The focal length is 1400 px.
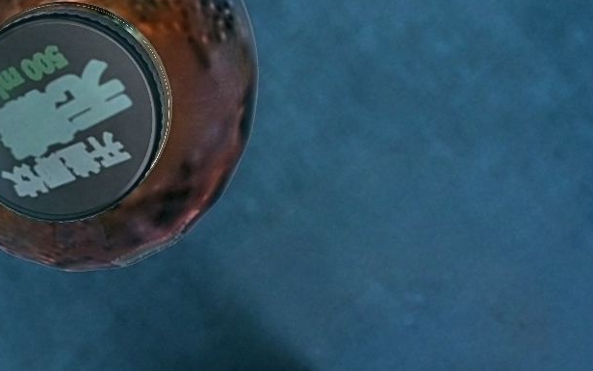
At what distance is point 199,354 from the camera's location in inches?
15.88

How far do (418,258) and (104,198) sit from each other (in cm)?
21.4

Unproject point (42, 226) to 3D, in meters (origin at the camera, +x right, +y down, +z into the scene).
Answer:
(-0.043, 0.007, 0.235)

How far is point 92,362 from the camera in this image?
402 millimetres

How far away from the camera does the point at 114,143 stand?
0.200m

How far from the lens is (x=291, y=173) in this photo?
0.399 metres

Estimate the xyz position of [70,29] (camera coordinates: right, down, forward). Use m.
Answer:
(-0.032, -0.022, 0.197)

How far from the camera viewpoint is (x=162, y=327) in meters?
0.402

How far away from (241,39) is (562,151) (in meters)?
0.183

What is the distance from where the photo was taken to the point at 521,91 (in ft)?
1.312

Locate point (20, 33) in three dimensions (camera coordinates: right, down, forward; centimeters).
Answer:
(-3.9, -2.2, 19.7)

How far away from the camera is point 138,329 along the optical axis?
0.401 meters

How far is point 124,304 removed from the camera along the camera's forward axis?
40.0 cm

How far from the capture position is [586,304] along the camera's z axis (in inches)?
16.10

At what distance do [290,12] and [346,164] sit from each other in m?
0.046
